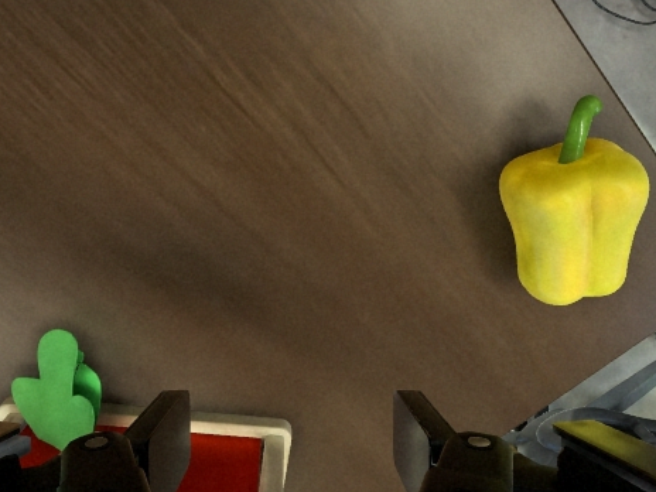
sideways alignment to the yellow bell pepper (centimetres): right by 10
lateral move to align with the surface at 51,190 (centimetres): left by 10
planar gripper move to the surface at 334,283 (centimetres): right by 2 and up by 3
